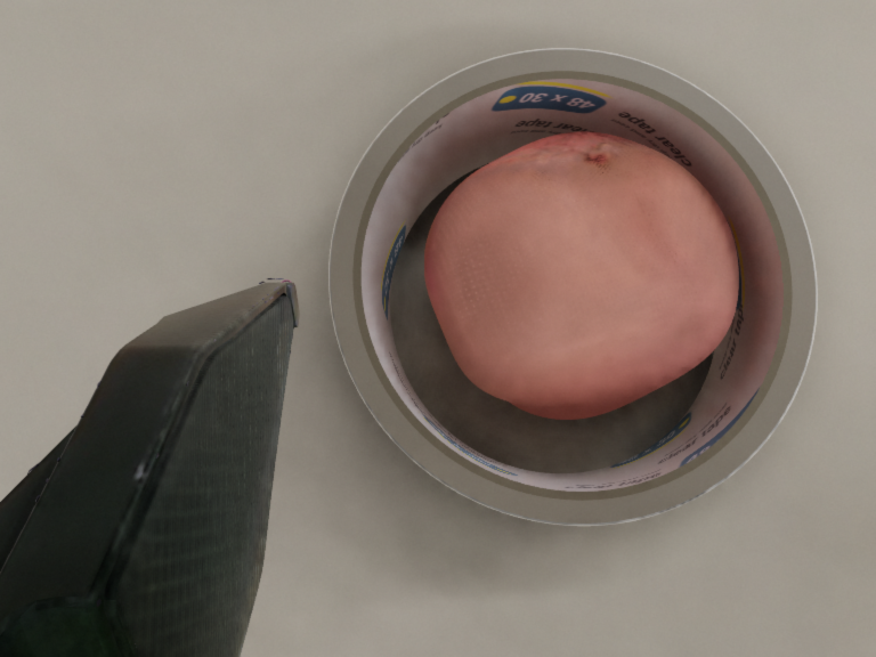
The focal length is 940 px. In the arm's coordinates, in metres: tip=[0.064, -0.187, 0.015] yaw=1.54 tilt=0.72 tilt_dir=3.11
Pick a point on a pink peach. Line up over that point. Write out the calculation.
Pink peach: pixel (595, 325)
Spot straight below the gripper: (557, 322)
Offset right in the picture ≈ 0.006 m
Offset up in the picture ≈ -0.001 m
Picture right, in the arm's axes = (cos(yaw), sin(yaw)) = (cos(1.54), sin(1.54)) = (0.031, 1.000)
Picture up, in the arm's axes = (-sin(yaw), cos(yaw)) = (-1.000, 0.031)
Move = offset right × picture right + offset up × picture up = 0.006 × (0.031, 1.000) + (-0.001) × (-1.000, 0.031) = (0.001, 0.006) m
Target = tip + move = (0.064, -0.187) + (0.001, 0.006) = (0.065, -0.181) m
Distance to move = √(0.001² + 0.006²) = 0.006 m
Lined up before moving (within 0.02 m)? 0.006 < 0.02, so yes
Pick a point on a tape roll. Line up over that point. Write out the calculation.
Tape roll: pixel (667, 472)
Spot straight below the gripper: (557, 322)
Offset right in the picture ≈ 0.019 m
Offset up in the picture ≈ -0.025 m
Picture right, in the arm's axes = (cos(yaw), sin(yaw)) = (cos(1.54), sin(1.54)) = (0.031, 1.000)
Picture up, in the arm's axes = (-sin(yaw), cos(yaw)) = (-1.000, 0.031)
Move = offset right × picture right + offset up × picture up = 0.019 × (0.031, 1.000) + (-0.025) × (-1.000, 0.031) = (0.026, 0.018) m
Target = tip + move = (0.064, -0.187) + (0.026, 0.018) = (0.090, -0.169) m
Distance to move = √(0.026² + 0.018²) = 0.032 m
Lined up before moving (within 0.02 m)? 0.032 ≥ 0.02, so no
